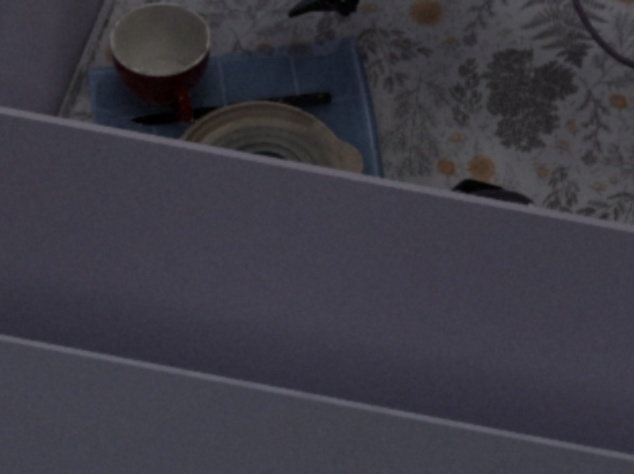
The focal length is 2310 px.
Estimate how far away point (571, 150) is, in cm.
254.4
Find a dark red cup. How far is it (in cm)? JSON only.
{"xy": [178, 41], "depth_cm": 260.7}
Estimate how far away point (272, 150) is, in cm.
253.0
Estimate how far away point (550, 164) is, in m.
2.53
